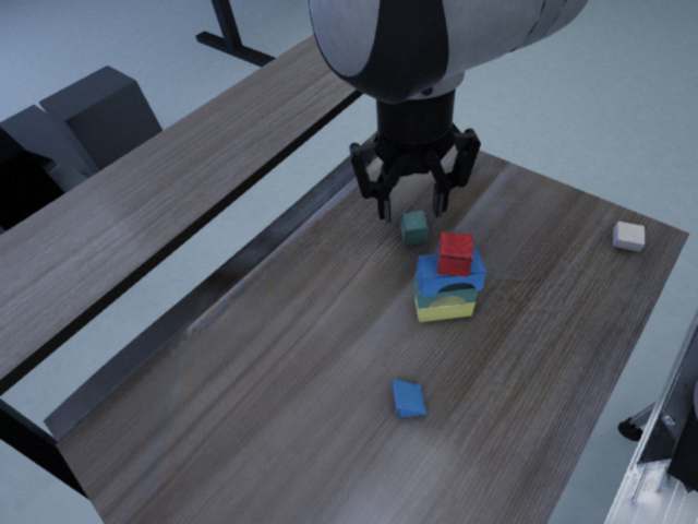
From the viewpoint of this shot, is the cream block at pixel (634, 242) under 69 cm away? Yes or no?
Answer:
yes
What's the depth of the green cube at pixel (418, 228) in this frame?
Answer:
approx. 51.5 cm
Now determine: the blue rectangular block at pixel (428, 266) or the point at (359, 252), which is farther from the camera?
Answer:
the point at (359, 252)
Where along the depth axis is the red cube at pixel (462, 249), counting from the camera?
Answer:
approx. 37.7 cm
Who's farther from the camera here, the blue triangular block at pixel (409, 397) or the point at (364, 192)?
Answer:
the point at (364, 192)
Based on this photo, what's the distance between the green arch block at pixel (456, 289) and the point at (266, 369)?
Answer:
approx. 22.0 cm
